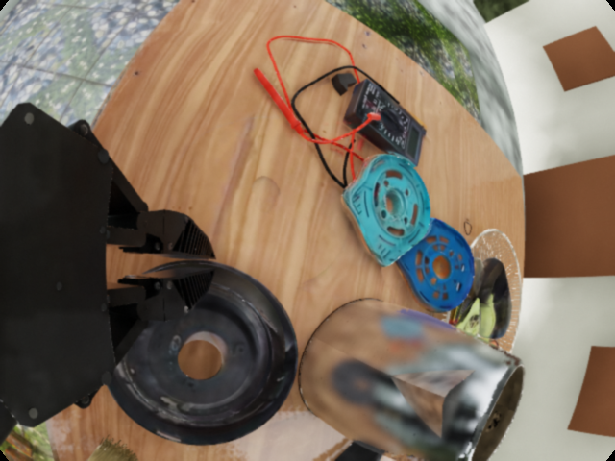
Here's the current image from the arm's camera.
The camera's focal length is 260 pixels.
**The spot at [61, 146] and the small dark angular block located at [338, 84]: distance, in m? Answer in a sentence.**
The spot at [61, 146] and the small dark angular block located at [338, 84] are 0.302 metres apart.

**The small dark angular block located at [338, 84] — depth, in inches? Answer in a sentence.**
The z-distance from the camera to the small dark angular block located at [338, 84] is 11.1 inches.

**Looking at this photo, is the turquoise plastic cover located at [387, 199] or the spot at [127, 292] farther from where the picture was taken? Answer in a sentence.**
Checking the turquoise plastic cover located at [387, 199] against the spot at [127, 292], the farther from the camera turns out to be the turquoise plastic cover located at [387, 199].

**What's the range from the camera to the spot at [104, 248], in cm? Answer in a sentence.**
The camera sees the spot at [104, 248] at a depth of 6.4 centimetres.

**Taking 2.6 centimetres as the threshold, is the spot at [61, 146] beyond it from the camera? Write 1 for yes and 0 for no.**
1

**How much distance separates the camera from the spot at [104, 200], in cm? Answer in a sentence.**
The spot at [104, 200] is at a depth of 6.5 centimetres.

